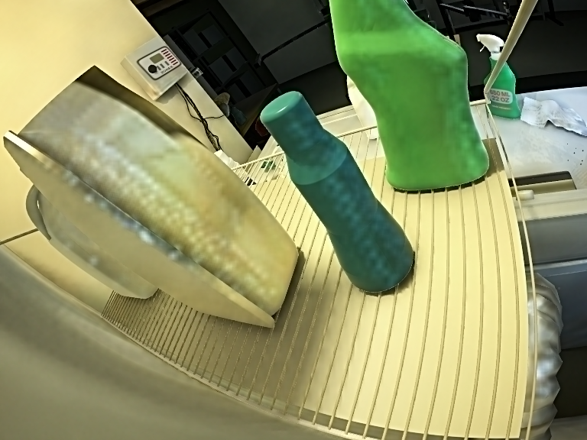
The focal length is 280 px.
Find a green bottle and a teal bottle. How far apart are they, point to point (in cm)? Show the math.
Green bottle: at (403, 62), depth: about 15.6 cm
Teal bottle: at (338, 208), depth: about 15.2 cm
Gap in the image plane: about 10.9 cm
Depth gap = 15.6 - 15.2 = 0.4 cm
Total distance = sqrt(gap in the image plane^2 + depth gap^2) = sqrt(10.9^2 + 0.4^2) = 10.9 cm
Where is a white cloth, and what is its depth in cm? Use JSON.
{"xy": [538, 117], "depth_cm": 58.0}
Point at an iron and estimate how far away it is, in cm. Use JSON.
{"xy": [219, 236], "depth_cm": 18.4}
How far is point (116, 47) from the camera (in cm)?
72.2
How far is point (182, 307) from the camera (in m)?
0.324
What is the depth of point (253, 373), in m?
0.215
